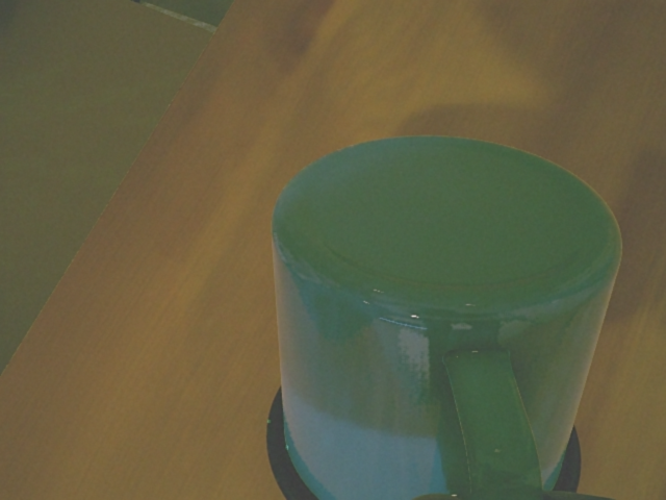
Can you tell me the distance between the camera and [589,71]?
0.293 meters

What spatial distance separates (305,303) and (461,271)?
1.31 inches

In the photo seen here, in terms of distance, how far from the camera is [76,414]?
25.7 cm

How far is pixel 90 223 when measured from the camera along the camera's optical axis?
455mm

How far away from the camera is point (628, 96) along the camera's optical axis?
28.9cm

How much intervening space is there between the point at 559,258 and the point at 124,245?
18.5 cm

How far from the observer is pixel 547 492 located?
12.7 centimetres

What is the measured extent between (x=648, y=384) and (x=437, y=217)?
5.57 inches

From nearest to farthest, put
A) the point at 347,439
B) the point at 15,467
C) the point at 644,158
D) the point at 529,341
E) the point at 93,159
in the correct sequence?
the point at 529,341
the point at 347,439
the point at 15,467
the point at 644,158
the point at 93,159

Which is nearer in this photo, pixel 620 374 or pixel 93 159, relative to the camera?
pixel 620 374

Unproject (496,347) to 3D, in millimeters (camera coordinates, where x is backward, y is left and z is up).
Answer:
(-135, -32, -19)

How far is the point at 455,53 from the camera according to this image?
298 mm

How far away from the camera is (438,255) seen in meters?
0.146

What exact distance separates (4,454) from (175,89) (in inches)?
11.63

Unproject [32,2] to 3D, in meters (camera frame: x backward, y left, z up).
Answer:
(-0.505, 0.218, 0.179)

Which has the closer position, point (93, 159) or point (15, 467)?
point (15, 467)

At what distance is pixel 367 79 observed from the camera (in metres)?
0.296
